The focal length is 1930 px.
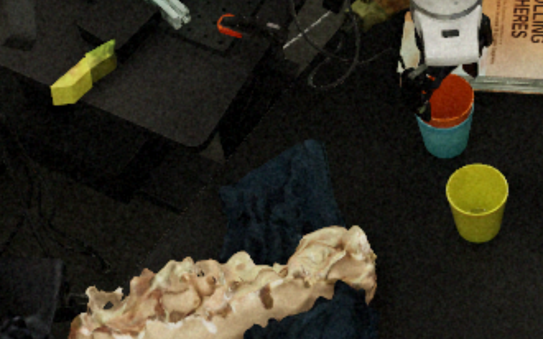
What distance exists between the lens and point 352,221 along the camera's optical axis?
2.502 metres

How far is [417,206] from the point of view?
2.504 m

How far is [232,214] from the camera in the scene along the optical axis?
2.518 metres

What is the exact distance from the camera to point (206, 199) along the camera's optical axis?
2.546 m

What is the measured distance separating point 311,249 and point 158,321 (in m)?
0.208

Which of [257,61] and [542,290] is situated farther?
[257,61]

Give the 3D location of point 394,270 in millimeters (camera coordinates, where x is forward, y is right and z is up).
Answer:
(2452, 156, -129)

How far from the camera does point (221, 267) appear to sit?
2.416 m

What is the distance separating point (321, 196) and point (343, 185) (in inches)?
1.33

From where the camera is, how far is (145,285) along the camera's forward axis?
7.966 feet

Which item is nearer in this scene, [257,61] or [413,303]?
[413,303]

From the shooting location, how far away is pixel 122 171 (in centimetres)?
326.0

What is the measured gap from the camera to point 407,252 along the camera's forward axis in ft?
8.088

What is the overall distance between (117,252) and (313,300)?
1072 mm

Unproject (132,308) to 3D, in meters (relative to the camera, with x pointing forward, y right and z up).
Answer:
(2.425, -0.173, -0.174)

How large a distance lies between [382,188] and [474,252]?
6.19 inches

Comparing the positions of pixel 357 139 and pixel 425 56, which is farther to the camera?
pixel 357 139
